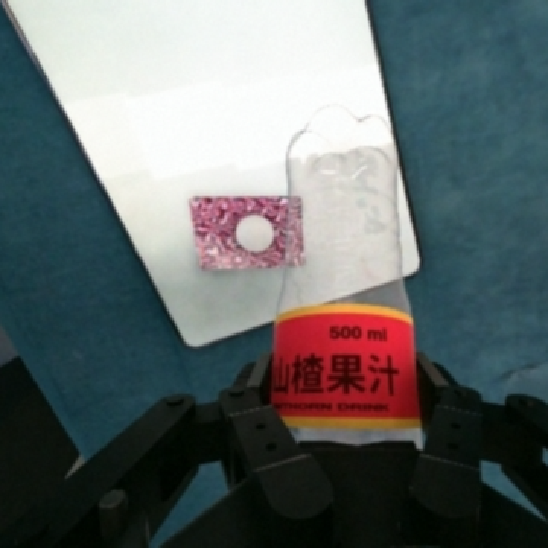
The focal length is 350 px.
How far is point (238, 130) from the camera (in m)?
0.257
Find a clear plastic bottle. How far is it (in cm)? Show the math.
Position in the image: (353, 180)
Edges: (281, 284), (403, 274)
Apparent size = sqrt((403 - 281)^2 + (284 - 274)^2) = 122 px
Physical size ≈ 5.4 cm
Distance from the camera = focal length * physical size / apparent size = 350 * 5.4 / 122 = 15.5 cm
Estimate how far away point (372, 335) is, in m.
0.128
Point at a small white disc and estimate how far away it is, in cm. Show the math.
Position in the image: (262, 236)
Edges: (235, 233), (274, 233)
Apparent size = 274 - 235 = 39 px
Physical size ≈ 2.9 cm
Distance from the camera = focal length * physical size / apparent size = 350 * 2.9 / 39 = 26.0 cm
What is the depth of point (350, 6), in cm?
23.9
